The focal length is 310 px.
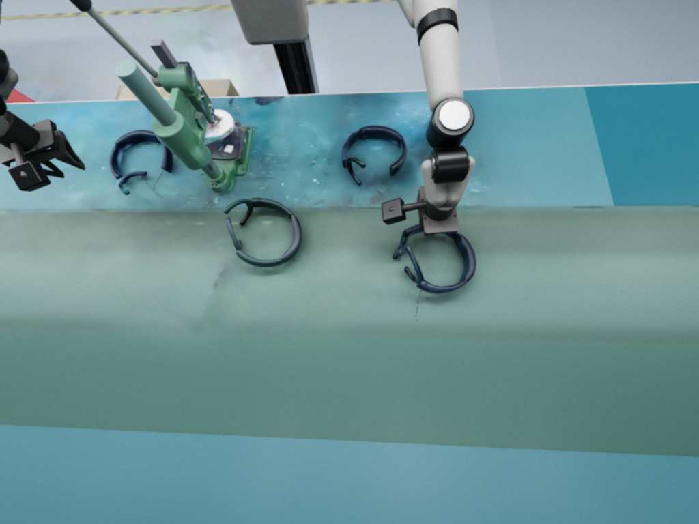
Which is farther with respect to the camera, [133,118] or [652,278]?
[133,118]

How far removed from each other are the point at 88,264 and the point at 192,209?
279 mm

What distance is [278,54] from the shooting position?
3.145 ft

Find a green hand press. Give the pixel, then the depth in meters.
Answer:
(186, 102), 0.617 meters

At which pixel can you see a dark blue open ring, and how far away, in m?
(465, 253), 0.666 m

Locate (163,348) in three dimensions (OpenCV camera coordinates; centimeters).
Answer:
(-40.9, 19.0, 67.2)

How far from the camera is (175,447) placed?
0.609 m

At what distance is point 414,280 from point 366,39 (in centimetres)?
188.8

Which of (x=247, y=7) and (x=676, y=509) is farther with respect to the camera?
(x=247, y=7)

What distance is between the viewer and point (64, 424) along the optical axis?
2.092ft

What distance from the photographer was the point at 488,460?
1.866 feet

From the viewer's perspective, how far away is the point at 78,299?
71.8 centimetres

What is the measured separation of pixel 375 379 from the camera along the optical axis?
62.5 cm

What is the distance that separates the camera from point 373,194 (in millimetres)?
747

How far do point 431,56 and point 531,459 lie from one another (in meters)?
0.722

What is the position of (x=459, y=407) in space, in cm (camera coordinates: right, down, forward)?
(21.7, 28.6, 60.1)

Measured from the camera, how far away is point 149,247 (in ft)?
2.449

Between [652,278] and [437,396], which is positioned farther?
[652,278]

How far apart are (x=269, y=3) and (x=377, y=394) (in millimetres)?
911
